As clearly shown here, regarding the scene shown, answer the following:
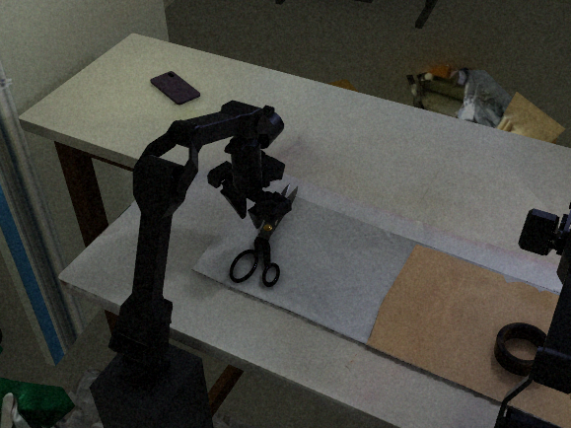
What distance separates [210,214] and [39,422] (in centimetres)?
94.8

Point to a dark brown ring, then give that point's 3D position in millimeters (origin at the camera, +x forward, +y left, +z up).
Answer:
[534, 337], at (1296, -436, -217)

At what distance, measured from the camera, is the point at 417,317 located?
53.46 inches

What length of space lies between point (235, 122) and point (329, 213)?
38.7cm

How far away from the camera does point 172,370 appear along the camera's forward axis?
129.7cm

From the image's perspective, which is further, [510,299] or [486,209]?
[486,209]

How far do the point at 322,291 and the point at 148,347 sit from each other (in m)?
0.353

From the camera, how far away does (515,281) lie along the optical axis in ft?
4.647

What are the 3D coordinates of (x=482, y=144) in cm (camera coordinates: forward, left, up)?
(174.3, -46.7, 16.4)

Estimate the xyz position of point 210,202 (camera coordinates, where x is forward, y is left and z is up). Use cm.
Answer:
(161.8, 16.4, 2.5)

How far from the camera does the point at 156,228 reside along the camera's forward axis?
45.34 inches

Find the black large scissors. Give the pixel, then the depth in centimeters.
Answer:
(265, 237), 150.3 centimeters

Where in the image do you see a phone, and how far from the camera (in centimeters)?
[186,93], 192.5 centimeters

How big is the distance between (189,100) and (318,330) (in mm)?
817

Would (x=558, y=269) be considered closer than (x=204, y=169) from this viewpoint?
Yes

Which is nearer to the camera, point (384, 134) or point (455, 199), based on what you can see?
point (455, 199)

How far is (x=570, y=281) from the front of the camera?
836mm

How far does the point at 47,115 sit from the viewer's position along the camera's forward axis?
1882mm

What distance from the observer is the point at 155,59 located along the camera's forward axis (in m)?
2.072

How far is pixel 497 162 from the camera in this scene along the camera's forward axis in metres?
1.692
